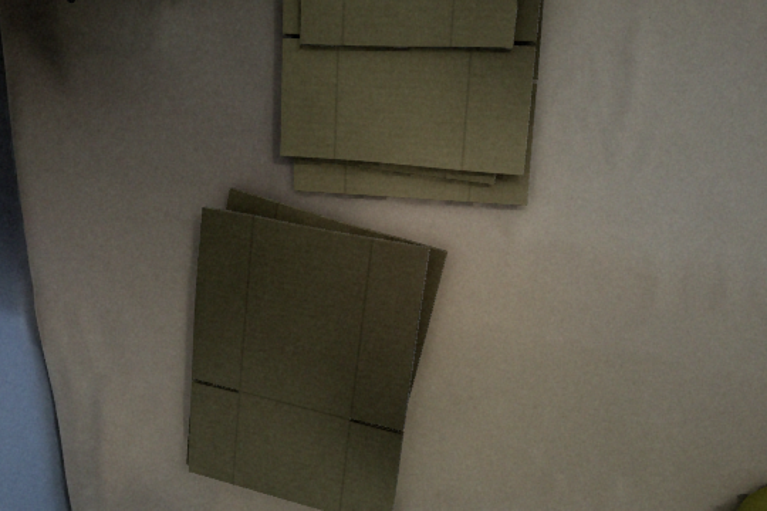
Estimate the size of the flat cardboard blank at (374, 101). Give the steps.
Actual size ≈ 21.2 cm
Edge pixels: (281, 96), (529, 110)
Size in pixels = √((529 − 281)² + (110 − 96)²) = 248 px
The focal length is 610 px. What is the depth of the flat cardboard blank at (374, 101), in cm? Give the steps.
Distance from the camera = focal length × actual size ÷ size in pixels = 610 × 21.2 ÷ 248 = 52.1 cm
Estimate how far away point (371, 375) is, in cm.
54.0
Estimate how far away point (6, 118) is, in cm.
66.6
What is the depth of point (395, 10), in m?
0.483
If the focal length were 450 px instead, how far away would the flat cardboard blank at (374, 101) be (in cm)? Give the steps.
Distance from the camera = focal length × actual size ÷ size in pixels = 450 × 21.2 ÷ 248 = 38.5 cm
